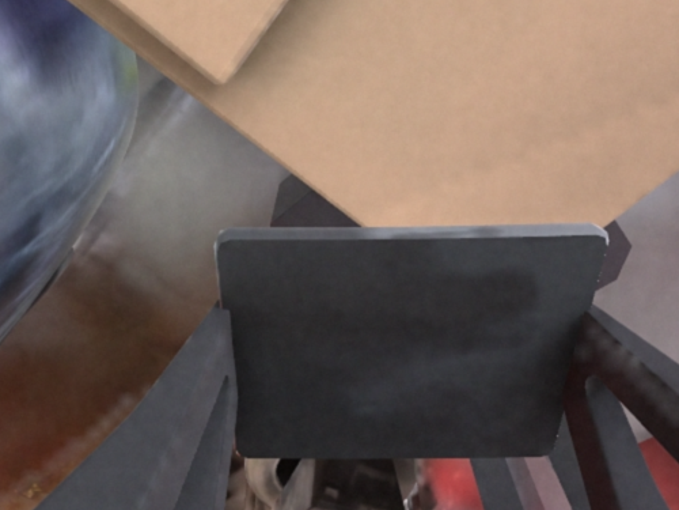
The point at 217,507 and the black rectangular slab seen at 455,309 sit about 5.7 cm from each other.
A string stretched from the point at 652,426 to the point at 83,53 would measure 55.8 cm.
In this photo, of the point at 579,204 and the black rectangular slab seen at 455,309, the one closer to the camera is the black rectangular slab seen at 455,309.
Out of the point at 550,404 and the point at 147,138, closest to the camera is the point at 550,404.
